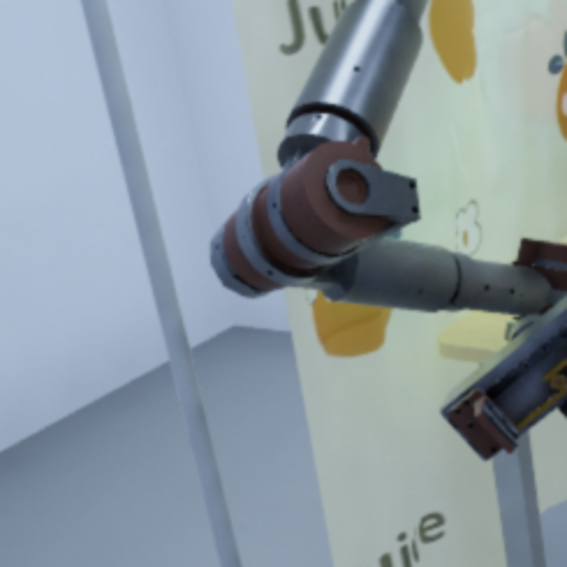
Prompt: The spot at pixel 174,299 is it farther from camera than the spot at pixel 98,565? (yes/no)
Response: no

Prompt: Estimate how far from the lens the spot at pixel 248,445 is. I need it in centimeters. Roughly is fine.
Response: 226 cm

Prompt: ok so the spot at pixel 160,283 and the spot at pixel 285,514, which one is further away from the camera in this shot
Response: the spot at pixel 285,514

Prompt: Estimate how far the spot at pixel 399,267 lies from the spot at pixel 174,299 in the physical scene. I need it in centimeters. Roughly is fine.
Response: 20 cm

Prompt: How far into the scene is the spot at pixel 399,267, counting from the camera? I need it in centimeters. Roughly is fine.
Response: 59 cm

